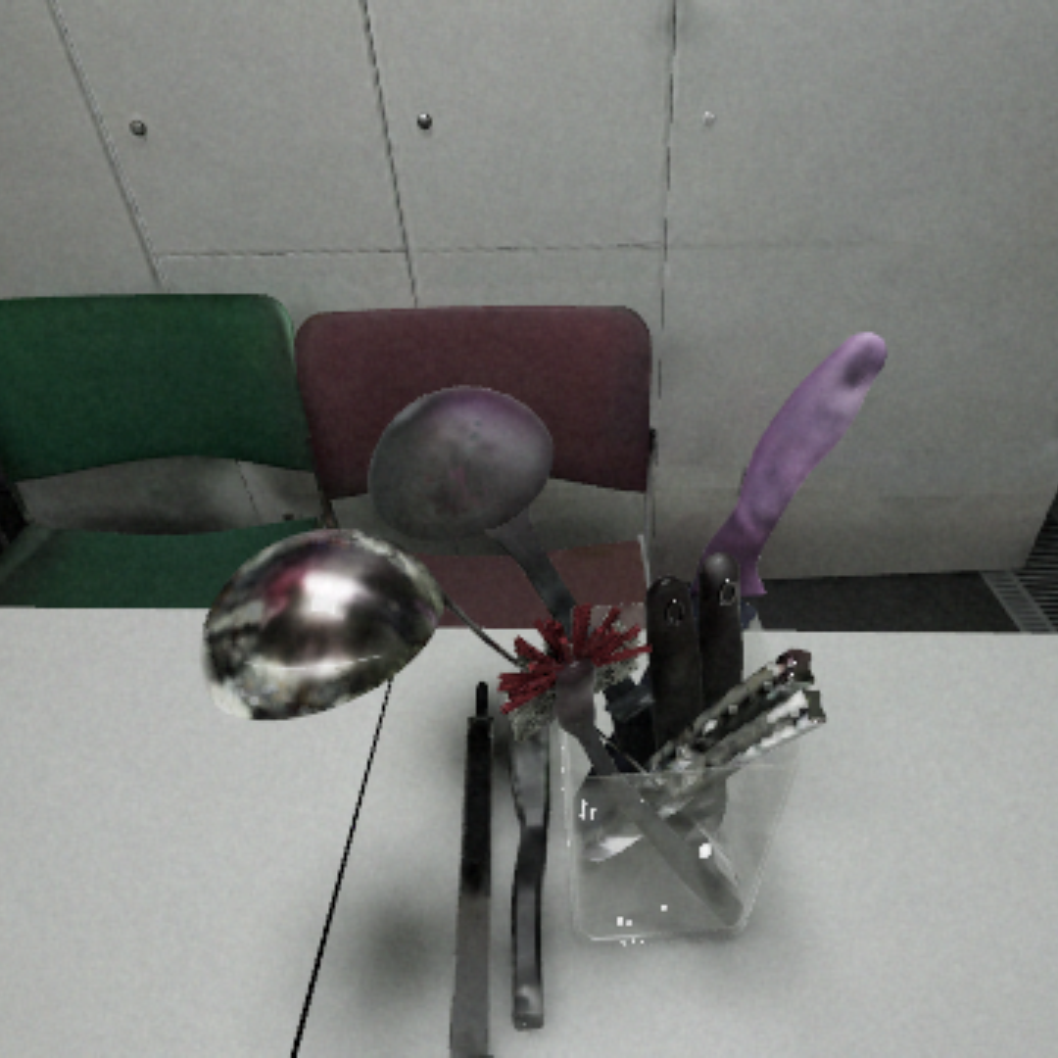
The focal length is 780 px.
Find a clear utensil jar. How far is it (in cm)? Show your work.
Location: (633, 889)
Edge pixels: (567, 837), (772, 844)
Apparent size = √((772 - 567)² + (844 - 837)²) = 205 px
True size ≈ 9.7 cm
Depth = focal length × true size / apparent size = 780 × 9.7 / 205 = 36.9 cm
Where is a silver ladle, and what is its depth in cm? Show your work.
Location: (289, 612)
Edge pixels: (200, 645), (448, 595)
Apparent size = √((448 - 200)² + (645 - 595)²) = 253 px
True size ≈ 8.6 cm
Depth = focal length × true size / apparent size = 780 × 8.6 / 253 = 26.5 cm
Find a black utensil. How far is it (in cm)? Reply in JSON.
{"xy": [677, 653], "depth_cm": 36.3}
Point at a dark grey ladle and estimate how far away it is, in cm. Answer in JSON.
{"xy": [459, 480], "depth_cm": 34.6}
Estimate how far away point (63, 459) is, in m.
1.18
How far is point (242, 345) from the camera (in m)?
1.09
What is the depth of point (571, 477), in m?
1.15
